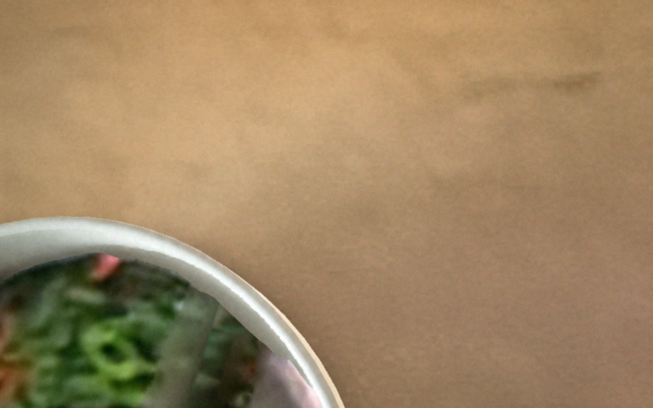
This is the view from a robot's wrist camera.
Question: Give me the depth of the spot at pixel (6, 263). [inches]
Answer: The camera sees the spot at pixel (6, 263) at a depth of 7.4 in.

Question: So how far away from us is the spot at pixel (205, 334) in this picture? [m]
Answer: From where the picture was taken, the spot at pixel (205, 334) is about 0.165 m away.

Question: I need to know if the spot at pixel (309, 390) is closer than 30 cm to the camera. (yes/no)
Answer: Yes

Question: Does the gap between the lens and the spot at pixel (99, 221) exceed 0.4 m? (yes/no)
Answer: No

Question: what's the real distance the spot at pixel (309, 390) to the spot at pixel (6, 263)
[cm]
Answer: Taking depth into account, the spot at pixel (309, 390) and the spot at pixel (6, 263) are 8.7 cm apart.

